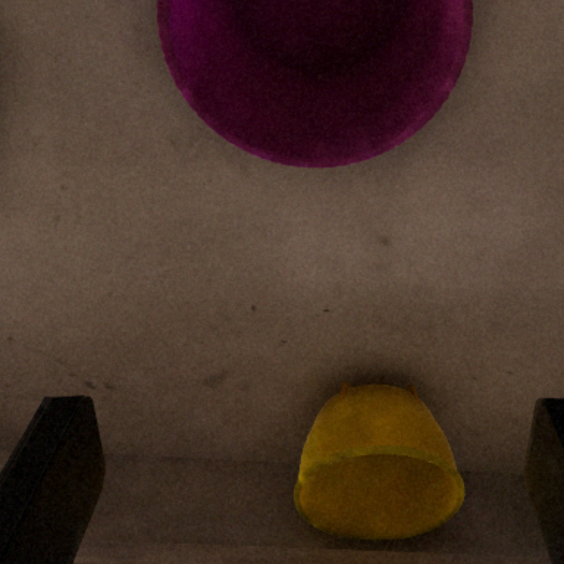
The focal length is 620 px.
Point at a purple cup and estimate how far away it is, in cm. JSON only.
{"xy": [303, 55], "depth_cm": 15.2}
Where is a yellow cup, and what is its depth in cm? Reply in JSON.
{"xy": [387, 475], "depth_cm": 24.5}
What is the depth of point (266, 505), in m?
0.247
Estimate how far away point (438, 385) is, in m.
0.233
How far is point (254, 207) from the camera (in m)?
0.184
